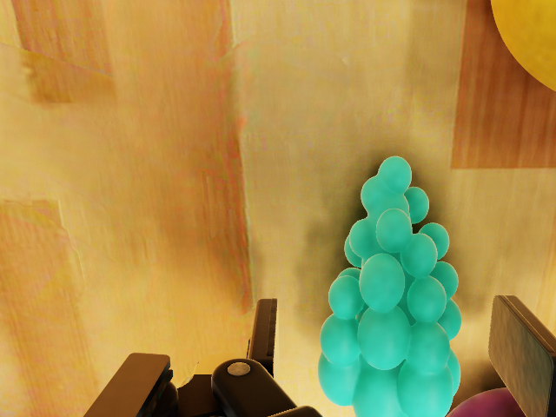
Prompt: What's the approach distance from the fingertips to the spot at (x=0, y=211), in inches?
Response: Approx. 0.5 inches.

Prompt: What's the approach distance from the fingertips to the spot at (x=48, y=147), in inches?
Response: Approx. 0.3 inches.

Prompt: In the wrist camera image, what side-to-side and up-down translation aligns the tool tip with the spot at (x=0, y=211), in inches?
Response: Left 4.8 inches, up 1.1 inches.

Prompt: Specify the displacement of the fingertips to the spot at (x=180, y=170), resolved along the gripper's left-right, up-down and forward-back axes. Give it in inches.
Response: Left 2.5 inches, up 1.7 inches, forward 0.3 inches.

Prompt: What two moves in the plane at right angles to the fingers would put the TCP in line with the spot at (x=48, y=147), in inches?
Response: Left 4.0 inches, up 2.0 inches.

